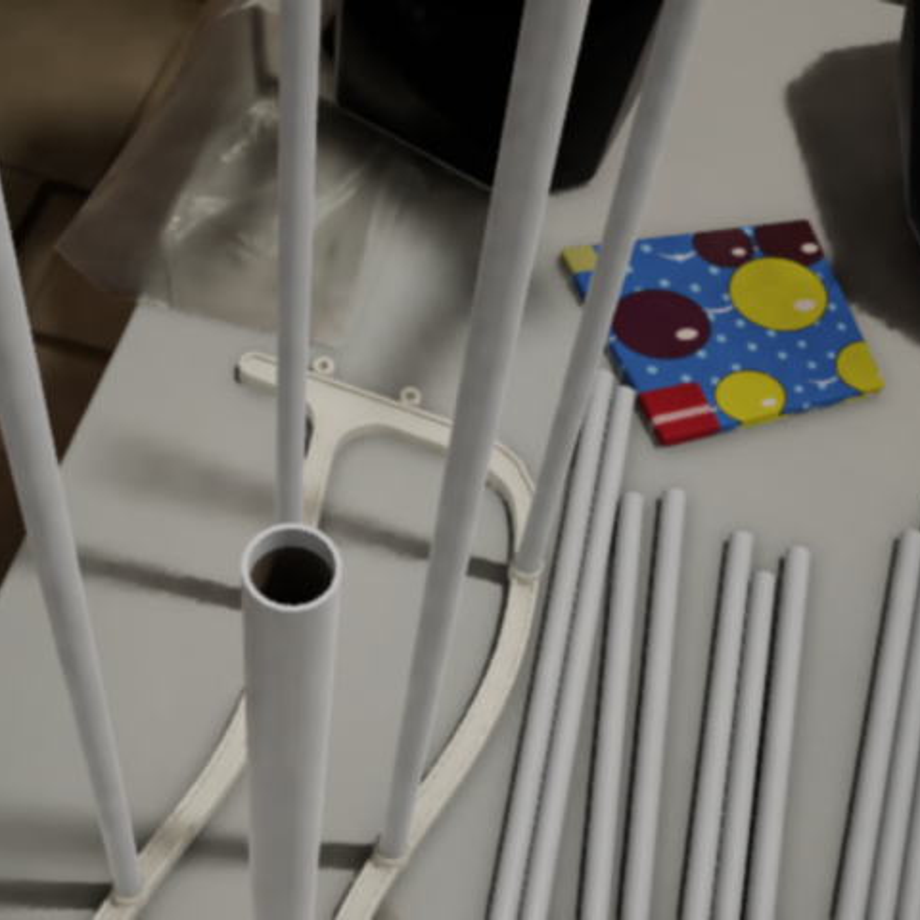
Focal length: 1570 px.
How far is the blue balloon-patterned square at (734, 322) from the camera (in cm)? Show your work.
Actual size ≈ 13.0 cm
Edges: (609, 354), (843, 296)
Size in the image = sqrt((843 - 609)^2 + (354 - 296)^2) = 241 px
Distance from the camera = focal length * actual size / size in the image = 1570 * 13.0 / 241 = 84.7 cm
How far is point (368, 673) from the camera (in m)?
0.709
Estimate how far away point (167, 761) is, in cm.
68.5
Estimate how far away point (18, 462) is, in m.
0.368
